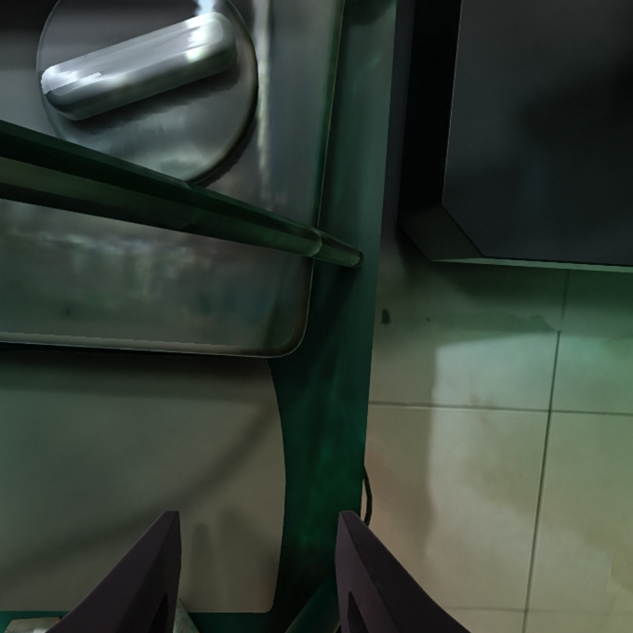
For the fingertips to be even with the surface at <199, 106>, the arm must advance 14 mm.
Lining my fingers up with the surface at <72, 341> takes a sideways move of 35 mm to the left.
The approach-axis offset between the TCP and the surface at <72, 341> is 7 mm.
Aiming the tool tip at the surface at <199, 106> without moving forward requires 9 mm to the left and 83 mm up.
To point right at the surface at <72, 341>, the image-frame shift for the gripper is up.
